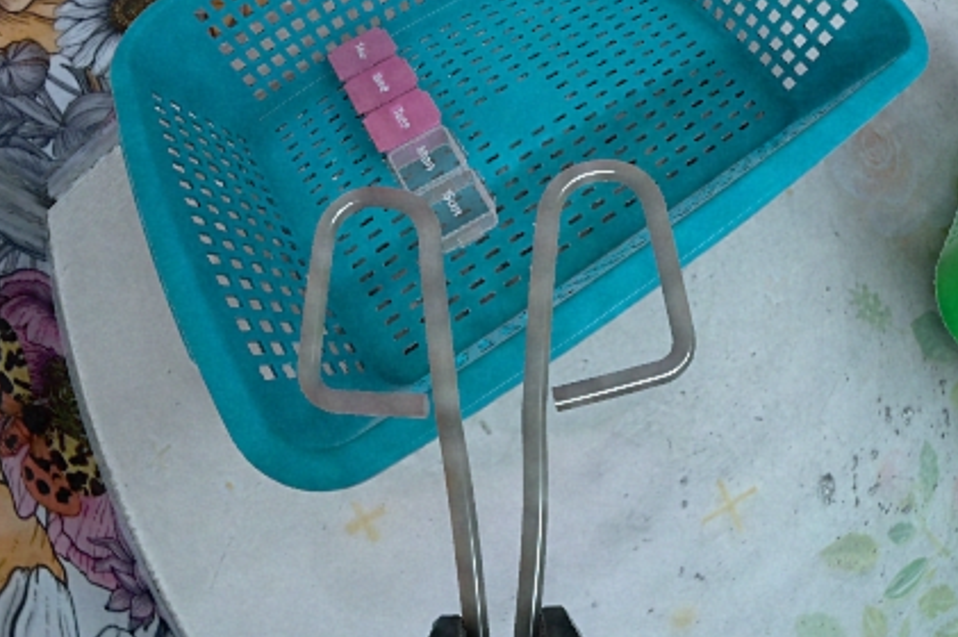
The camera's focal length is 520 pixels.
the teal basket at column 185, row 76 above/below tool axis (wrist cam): 130 mm up.
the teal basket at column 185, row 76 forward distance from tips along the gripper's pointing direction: 204 mm.
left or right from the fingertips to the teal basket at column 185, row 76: Left.
